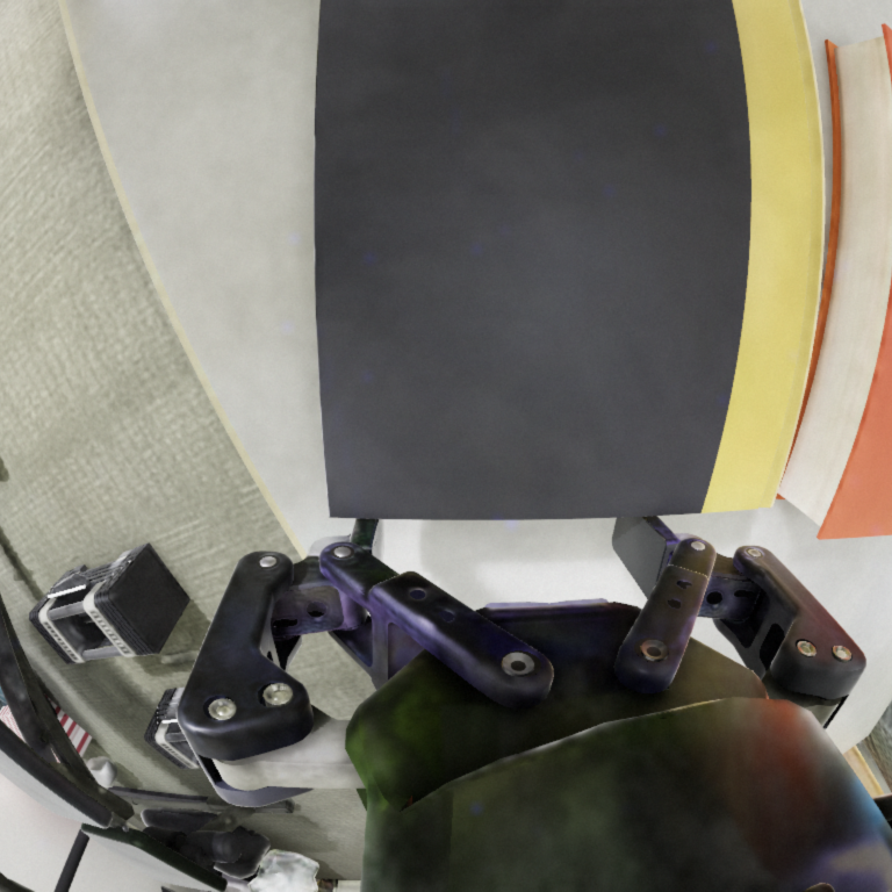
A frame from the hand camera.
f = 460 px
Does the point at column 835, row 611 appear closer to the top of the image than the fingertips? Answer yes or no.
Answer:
No.
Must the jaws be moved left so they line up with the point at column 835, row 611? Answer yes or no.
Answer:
No.
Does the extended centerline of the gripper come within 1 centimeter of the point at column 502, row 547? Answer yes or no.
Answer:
No.
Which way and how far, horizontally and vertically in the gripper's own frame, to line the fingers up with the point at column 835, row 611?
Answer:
Right by 11.1 inches, down by 4.4 inches.
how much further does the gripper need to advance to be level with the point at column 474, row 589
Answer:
0.6 inches.
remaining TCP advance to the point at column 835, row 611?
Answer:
0.9 inches.
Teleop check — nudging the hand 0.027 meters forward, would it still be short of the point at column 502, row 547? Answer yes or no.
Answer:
No.
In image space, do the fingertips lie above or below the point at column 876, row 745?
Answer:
Above.
